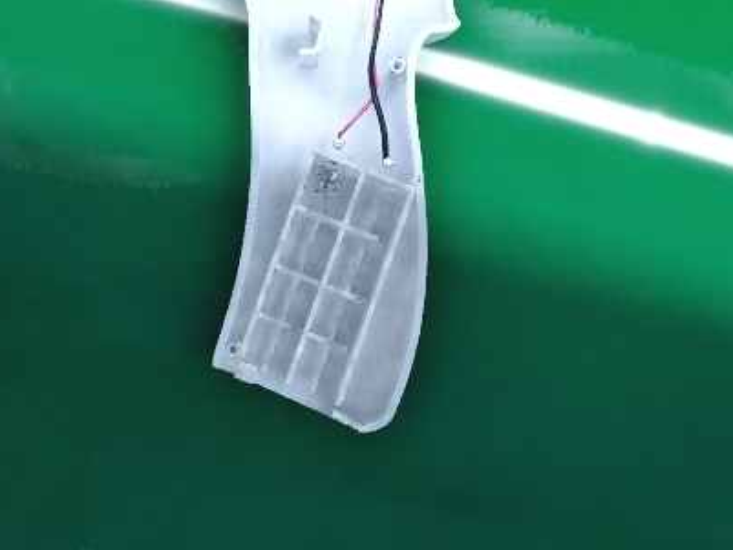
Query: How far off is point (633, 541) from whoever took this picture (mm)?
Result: 244
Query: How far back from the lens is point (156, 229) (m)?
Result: 0.238
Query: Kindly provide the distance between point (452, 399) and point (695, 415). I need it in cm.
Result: 5.8
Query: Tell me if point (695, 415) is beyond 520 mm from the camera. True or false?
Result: False
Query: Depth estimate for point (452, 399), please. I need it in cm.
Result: 24.2
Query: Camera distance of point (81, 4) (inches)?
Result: 9.5
